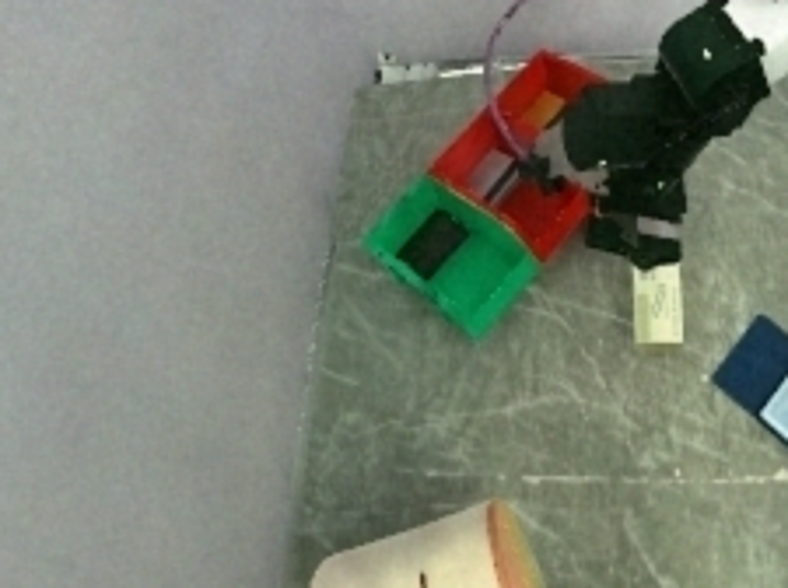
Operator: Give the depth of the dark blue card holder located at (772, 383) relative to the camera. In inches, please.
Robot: 24.3 in
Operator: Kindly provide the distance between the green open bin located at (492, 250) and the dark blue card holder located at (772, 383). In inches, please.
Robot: 15.2 in
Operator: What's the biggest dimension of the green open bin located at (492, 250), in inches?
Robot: 7.3 in
